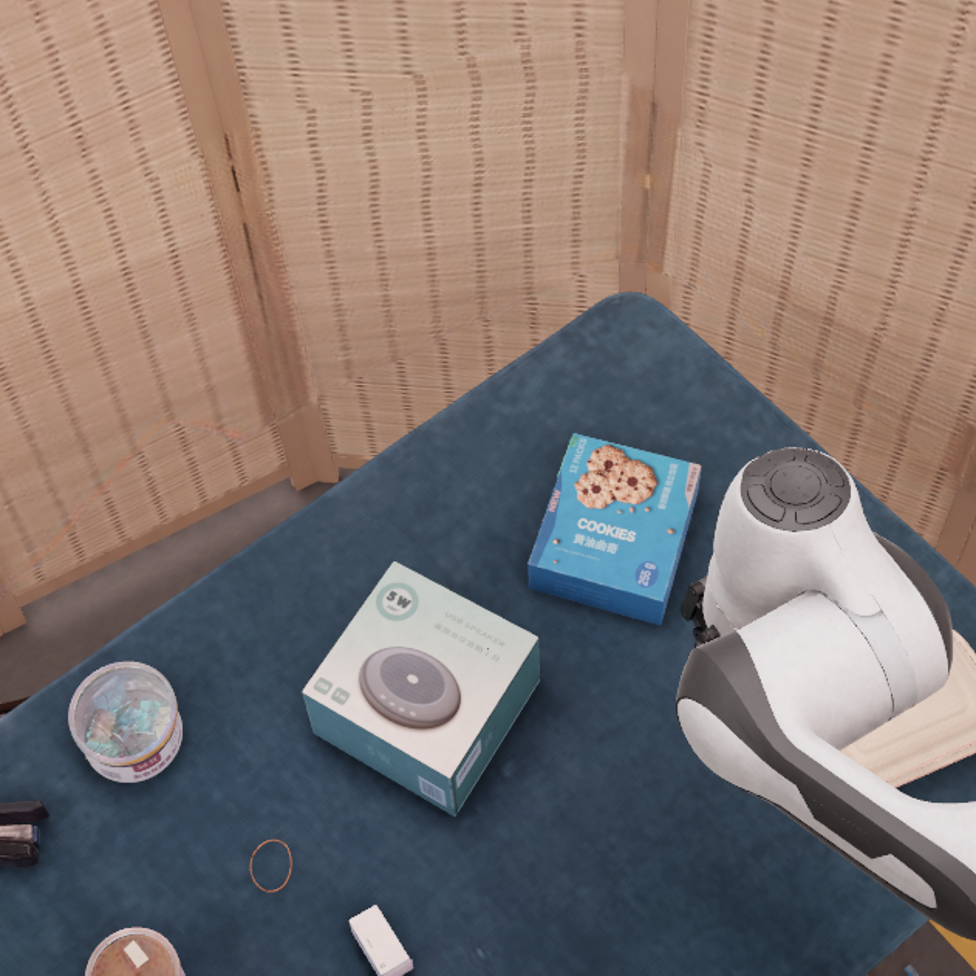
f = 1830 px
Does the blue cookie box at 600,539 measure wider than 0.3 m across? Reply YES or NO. NO.
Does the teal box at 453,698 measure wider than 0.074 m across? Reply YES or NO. YES.
